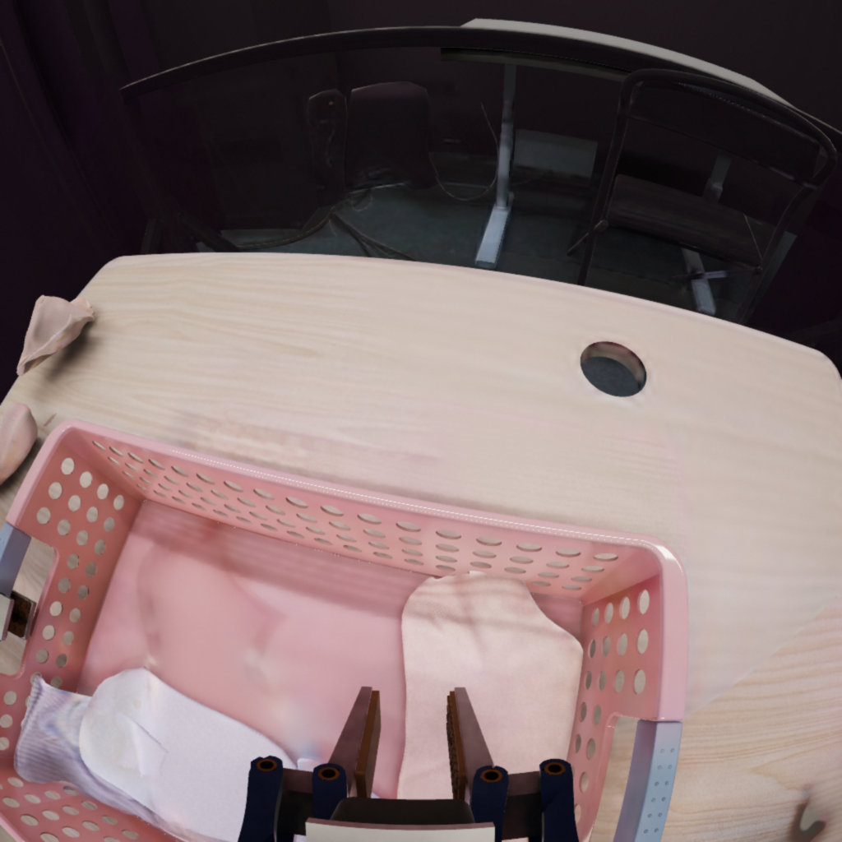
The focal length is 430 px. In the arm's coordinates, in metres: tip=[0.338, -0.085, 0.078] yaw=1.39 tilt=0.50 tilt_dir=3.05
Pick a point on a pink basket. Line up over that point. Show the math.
Pink basket: at (289, 631)
Spot straight below the gripper: (416, 706)
Error right in the picture ~ -0.064 m
Error up in the picture ~ 0.034 m
Picture right, in the arm's axes = (cos(yaw), sin(yaw)) = (cos(1.39), sin(1.39)) = (0.180, 0.984)
Picture up, in the arm's axes = (-sin(yaw), cos(yaw)) = (-0.984, 0.180)
Move = error right * picture right + error up * picture up = -0.064 * (0.180, 0.984) + 0.034 * (-0.984, 0.180) = (-0.045, -0.057) m
Goal = tip + move = (0.338, -0.085) + (-0.045, -0.057) = (0.293, -0.142) m
Length of the move = sqrt((-0.045)**2 + (-0.057)**2) = 0.073 m
Lined up before moving (within 0.02 m)? 0.073 >= 0.02, so no
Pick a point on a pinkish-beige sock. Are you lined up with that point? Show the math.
Pinkish-beige sock: at (57, 321)
Spot straight below the gripper: (416, 706)
Error right in the picture ~ -0.340 m
Error up in the picture ~ 0.259 m
Picture right, in the arm's axes = (cos(yaw), sin(yaw)) = (cos(1.39), sin(1.39)) = (0.180, 0.984)
Picture up, in the arm's axes = (-sin(yaw), cos(yaw)) = (-0.984, 0.180)
Move = error right * picture right + error up * picture up = -0.340 * (0.180, 0.984) + 0.259 * (-0.984, 0.180) = (-0.316, -0.288) m
Goal = tip + move = (0.338, -0.085) + (-0.316, -0.288) = (0.022, -0.373) m
Length of the move = sqrt((-0.316)**2 + (-0.288)**2) = 0.428 m
Lined up (within 0.02 m)? 0.428 >= 0.02, so no
